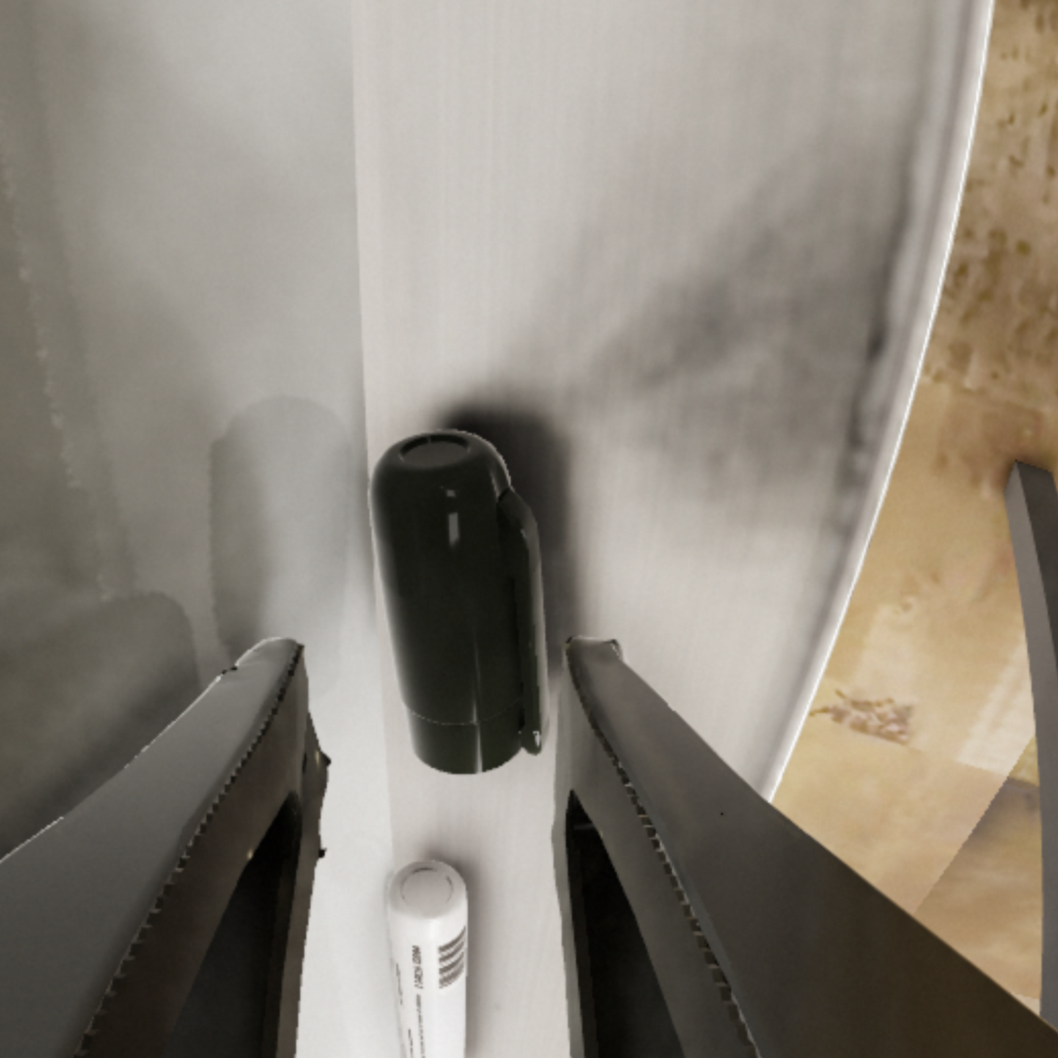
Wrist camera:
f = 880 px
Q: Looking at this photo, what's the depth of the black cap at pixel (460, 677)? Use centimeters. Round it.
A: 10 cm
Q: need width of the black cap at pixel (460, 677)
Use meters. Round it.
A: 0.02 m
